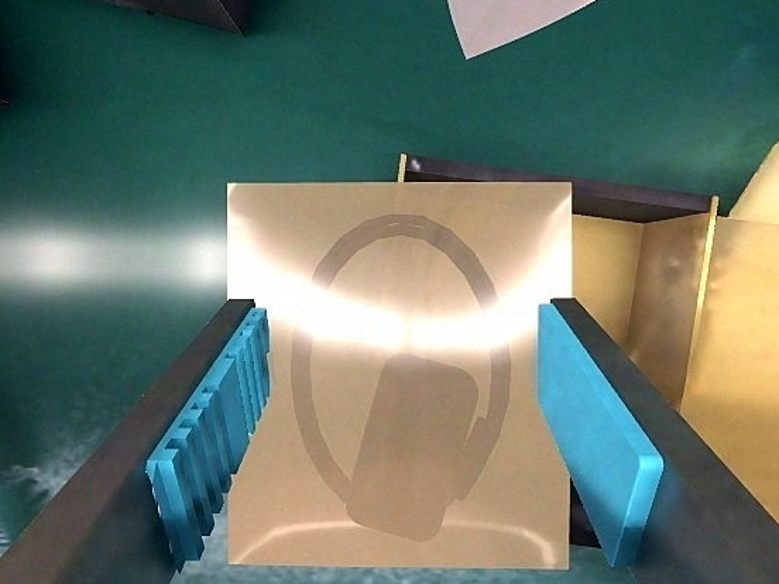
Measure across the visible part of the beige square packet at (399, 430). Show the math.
Physical size: about 9.0 cm
Endpoints: (399, 182), (399, 566)
Size in pixels = 566 - 182 = 384 px
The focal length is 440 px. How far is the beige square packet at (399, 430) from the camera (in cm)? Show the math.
Distance from the camera = focal length * physical size / size in pixels = 440 * 9.0 / 384 = 10.3 cm
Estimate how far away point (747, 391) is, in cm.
11.7
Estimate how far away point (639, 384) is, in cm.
7.0
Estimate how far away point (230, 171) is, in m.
0.16
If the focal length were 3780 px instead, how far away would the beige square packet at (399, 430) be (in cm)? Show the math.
Distance from the camera = focal length * physical size / size in pixels = 3780 * 9.0 / 384 = 88.6 cm
